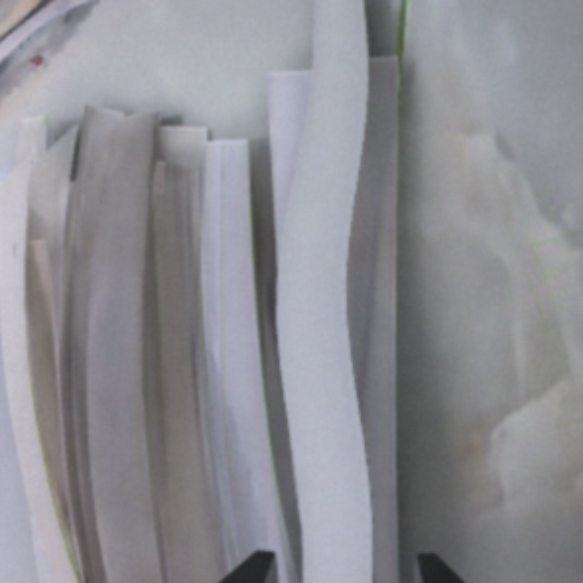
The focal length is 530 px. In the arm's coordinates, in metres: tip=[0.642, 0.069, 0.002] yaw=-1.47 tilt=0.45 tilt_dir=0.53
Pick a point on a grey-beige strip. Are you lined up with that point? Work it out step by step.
Grey-beige strip: at (182, 548)
Where the gripper would land: (358, 558)
Offset right in the image ≈ -0.047 m
Offset up in the image ≈ -0.003 m
Image right, in the arm's axes = (cos(yaw), sin(yaw)) = (cos(-1.47), sin(-1.47)) = (0.101, -0.995)
Image up, in the arm's axes = (-sin(yaw), cos(yaw)) = (0.995, 0.101)
Move = offset right · image right + offset up · image up = -0.047 · (0.101, -0.995) + (-0.003) · (0.995, 0.101) = (-0.008, 0.046) m
Target = tip + move = (0.642, 0.069) + (-0.008, 0.046) = (0.634, 0.115) m
Distance to move = √((-0.008)² + 0.046²) = 0.047 m
Lined up (within 0.02 m)? 0.047 ≥ 0.02, so no
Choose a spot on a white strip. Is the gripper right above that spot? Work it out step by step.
White strip: at (312, 225)
Where the gripper would land: (358, 558)
Offset right in the image ≈ -0.014 m
Offset up in the image ≈ 0.084 m
Image right, in the arm's axes = (cos(yaw), sin(yaw)) = (cos(-1.47), sin(-1.47)) = (0.101, -0.995)
Image up, in the arm's axes = (-sin(yaw), cos(yaw)) = (0.995, 0.101)
Move = offset right · image right + offset up · image up = -0.014 · (0.101, -0.995) + 0.084 · (0.995, 0.101) = (0.082, 0.022) m
Target = tip + move = (0.642, 0.069) + (0.082, 0.022) = (0.724, 0.091) m
Distance to move = √(0.082² + 0.022²) = 0.085 m
Lined up (within 0.02 m)? 0.085 ≥ 0.02, so no
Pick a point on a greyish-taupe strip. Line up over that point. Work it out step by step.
Greyish-taupe strip: at (123, 434)
Where the gripper would land: (358, 558)
Offset right in the image ≈ -0.065 m
Offset up in the image ≈ 0.027 m
Image right, in the arm's axes = (cos(yaw), sin(yaw)) = (cos(-1.47), sin(-1.47)) = (0.101, -0.995)
Image up, in the arm's axes = (-sin(yaw), cos(yaw)) = (0.995, 0.101)
Move = offset right · image right + offset up · image up = -0.065 · (0.101, -0.995) + 0.027 · (0.995, 0.101) = (0.020, 0.067) m
Target = tip + move = (0.642, 0.069) + (0.020, 0.067) = (0.662, 0.136) m
Distance to move = √(0.020² + 0.067²) = 0.070 m
Lined up already (within 0.02 m)? 0.070 ≥ 0.02, so no
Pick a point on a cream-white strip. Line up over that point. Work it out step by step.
Cream-white strip: at (6, 221)
Where the gripper would land: (358, 558)
Offset right in the image ≈ -0.134 m
Offset up in the image ≈ 0.096 m
Image right, in the arm's axes = (cos(yaw), sin(yaw)) = (cos(-1.47), sin(-1.47)) = (0.101, -0.995)
Image up, in the arm's axes = (-sin(yaw), cos(yaw)) = (0.995, 0.101)
Move = offset right · image right + offset up · image up = -0.134 · (0.101, -0.995) + 0.096 · (0.995, 0.101) = (0.082, 0.143) m
Target = tip + move = (0.642, 0.069) + (0.082, 0.143) = (0.724, 0.212) m
Distance to move = √(0.082² + 0.143²) = 0.165 m
Lined up already (within 0.02 m)? 0.165 ≥ 0.02, so no
